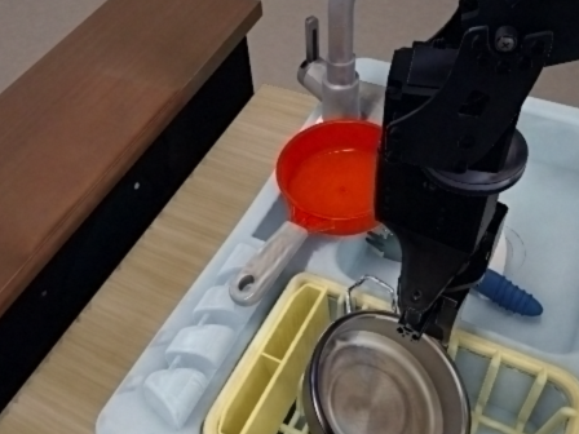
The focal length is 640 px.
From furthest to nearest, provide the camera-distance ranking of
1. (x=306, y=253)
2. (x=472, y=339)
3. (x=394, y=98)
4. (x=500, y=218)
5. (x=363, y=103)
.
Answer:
1. (x=363, y=103)
2. (x=306, y=253)
3. (x=472, y=339)
4. (x=500, y=218)
5. (x=394, y=98)

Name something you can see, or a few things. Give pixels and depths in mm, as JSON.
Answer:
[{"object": "orange kitchen utensil", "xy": [315, 181], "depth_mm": 475}, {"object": "yellow dish rack", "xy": [274, 392], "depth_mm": 374}, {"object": "blue handled fork", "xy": [502, 295], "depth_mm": 451}, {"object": "silver metal pot", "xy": [419, 425], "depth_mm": 384}]

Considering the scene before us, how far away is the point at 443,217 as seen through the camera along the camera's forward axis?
0.874ft

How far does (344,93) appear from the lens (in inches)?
18.91

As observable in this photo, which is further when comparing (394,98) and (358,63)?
(358,63)

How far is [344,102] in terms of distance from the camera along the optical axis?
19.16 inches

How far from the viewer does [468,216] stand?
0.26 meters

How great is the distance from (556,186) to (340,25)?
0.767 ft

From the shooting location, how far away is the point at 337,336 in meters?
0.39

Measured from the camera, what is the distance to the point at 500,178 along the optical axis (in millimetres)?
239

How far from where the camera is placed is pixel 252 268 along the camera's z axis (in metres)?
0.39

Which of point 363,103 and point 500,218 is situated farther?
point 363,103

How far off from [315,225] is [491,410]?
0.16 m

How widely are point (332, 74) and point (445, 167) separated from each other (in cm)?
25.7

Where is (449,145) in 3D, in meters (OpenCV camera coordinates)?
(0.055, -0.025, 0.224)

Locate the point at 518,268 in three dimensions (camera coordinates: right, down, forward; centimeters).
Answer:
(17.3, 3.8, 48.9)

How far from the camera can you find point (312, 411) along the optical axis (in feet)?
1.14

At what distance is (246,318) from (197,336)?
1.45 inches
